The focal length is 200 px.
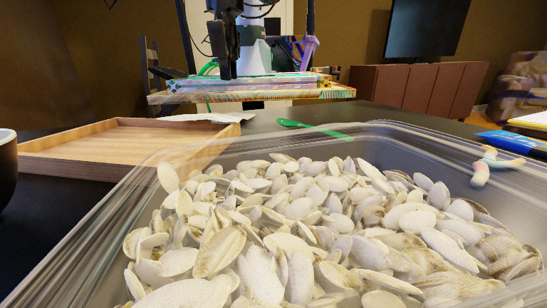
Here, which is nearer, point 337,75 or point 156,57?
point 337,75

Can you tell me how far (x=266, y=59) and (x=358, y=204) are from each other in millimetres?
644

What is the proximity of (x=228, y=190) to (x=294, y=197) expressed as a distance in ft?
0.138

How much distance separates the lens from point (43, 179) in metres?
0.239

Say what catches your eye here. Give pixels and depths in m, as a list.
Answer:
- snack packet (501, 138): 0.282 m
- folded napkin (208, 116): 0.346 m
- seed (259, 259): 0.075 m

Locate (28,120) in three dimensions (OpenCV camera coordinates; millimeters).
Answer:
(-1492, -206, 1229)

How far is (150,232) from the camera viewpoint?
0.088 m

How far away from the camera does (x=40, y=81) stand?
4.463 ft

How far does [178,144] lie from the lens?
310mm

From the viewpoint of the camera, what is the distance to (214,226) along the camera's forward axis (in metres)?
0.085

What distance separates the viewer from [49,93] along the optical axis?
1418 millimetres

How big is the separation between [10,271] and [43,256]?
0.050 feet

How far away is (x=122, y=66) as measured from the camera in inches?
72.22

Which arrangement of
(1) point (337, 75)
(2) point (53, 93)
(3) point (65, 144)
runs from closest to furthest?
(3) point (65, 144) < (1) point (337, 75) < (2) point (53, 93)

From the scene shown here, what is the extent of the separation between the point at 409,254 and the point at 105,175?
0.284 metres

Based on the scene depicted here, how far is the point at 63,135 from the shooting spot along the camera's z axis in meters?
0.323

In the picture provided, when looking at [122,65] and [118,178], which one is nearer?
[118,178]

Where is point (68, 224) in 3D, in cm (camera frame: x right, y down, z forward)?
(-17.2, 5.9, 16.9)
